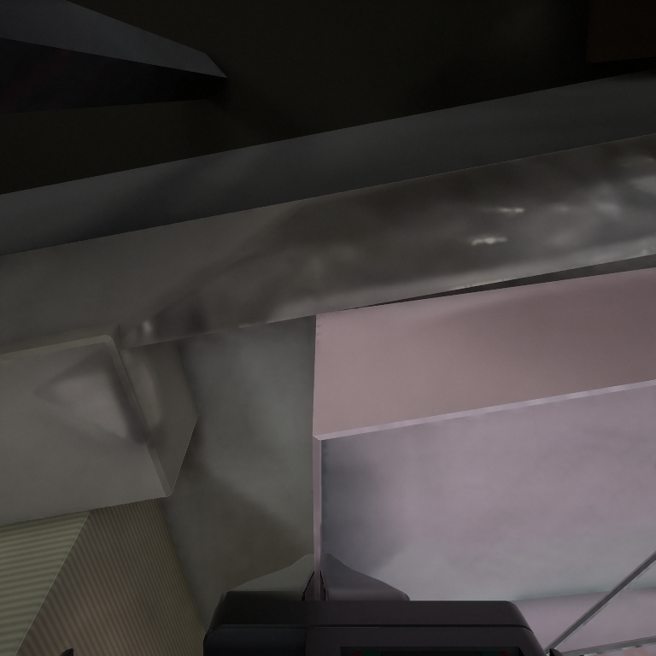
Nearer to camera: point (602, 588), or point (122, 97)?
Answer: point (602, 588)
distance from camera to point (237, 91)?
Answer: 83.3 centimeters
Which of these is closer to the viewer: point (557, 222) or point (48, 165)?
Answer: point (557, 222)
